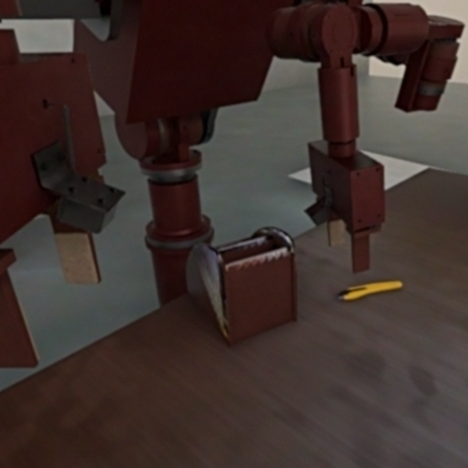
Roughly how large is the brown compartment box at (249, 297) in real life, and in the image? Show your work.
Physical size ≈ 12.4 cm
Edges: (234, 241), (259, 334)
Size in pixels = sqrt((259 - 234)^2 + (334 - 241)^2) = 96 px
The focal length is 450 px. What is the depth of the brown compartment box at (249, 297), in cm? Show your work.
Distance from the camera = focal length * physical size / size in pixels = 450 * 12.4 / 96 = 58.1 cm
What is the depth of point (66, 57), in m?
0.258
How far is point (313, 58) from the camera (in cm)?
52.2
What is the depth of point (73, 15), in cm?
52.2
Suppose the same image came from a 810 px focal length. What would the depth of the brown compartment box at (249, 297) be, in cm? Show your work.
Distance from the camera = focal length * physical size / size in pixels = 810 * 12.4 / 96 = 104.6 cm
